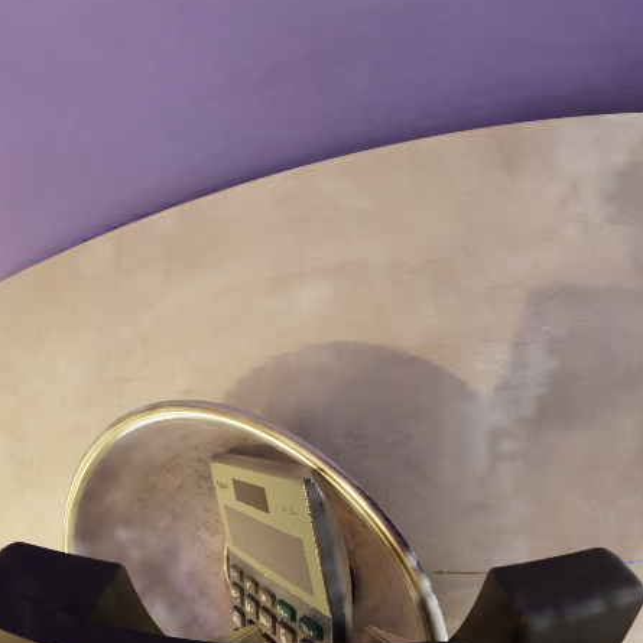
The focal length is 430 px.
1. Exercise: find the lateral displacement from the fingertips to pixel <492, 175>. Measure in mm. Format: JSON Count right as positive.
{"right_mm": 90}
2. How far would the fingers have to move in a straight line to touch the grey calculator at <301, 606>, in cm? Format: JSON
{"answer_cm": 1.2}
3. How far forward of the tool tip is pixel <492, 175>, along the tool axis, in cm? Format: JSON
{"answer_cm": 9.6}
